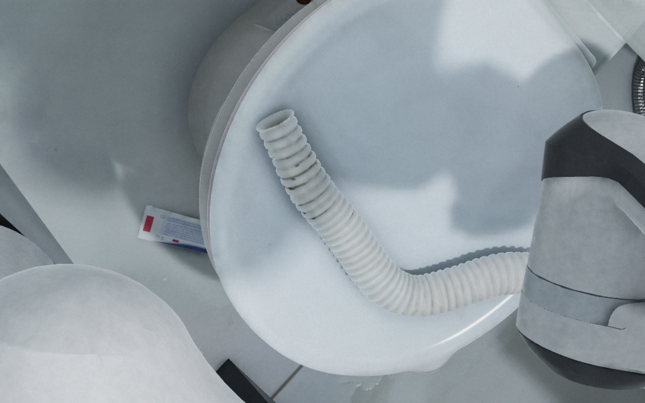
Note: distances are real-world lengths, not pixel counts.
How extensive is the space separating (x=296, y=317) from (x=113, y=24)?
0.489m

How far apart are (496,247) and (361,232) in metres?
0.168

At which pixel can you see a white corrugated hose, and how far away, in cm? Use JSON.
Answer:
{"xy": [355, 245], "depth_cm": 153.3}

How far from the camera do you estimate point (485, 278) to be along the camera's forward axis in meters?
1.577

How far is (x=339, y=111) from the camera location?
5.064 ft

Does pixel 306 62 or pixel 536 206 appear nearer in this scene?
pixel 306 62

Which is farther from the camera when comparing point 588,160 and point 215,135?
point 215,135

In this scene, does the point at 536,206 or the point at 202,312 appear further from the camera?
the point at 202,312

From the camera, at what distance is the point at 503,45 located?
158.5 centimetres

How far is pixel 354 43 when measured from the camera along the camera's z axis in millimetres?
1535

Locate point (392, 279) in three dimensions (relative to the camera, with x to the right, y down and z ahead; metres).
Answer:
(0.068, 0.076, 1.553)

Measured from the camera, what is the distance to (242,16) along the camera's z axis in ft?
6.273

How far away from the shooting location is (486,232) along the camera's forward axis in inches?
63.77

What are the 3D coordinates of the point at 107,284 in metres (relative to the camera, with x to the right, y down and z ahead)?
(-0.087, 0.034, 0.646)

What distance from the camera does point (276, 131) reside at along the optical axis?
1.486 metres

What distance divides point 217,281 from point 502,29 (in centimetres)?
57.0

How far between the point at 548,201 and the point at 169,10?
91.4cm

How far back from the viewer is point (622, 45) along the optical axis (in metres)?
1.676
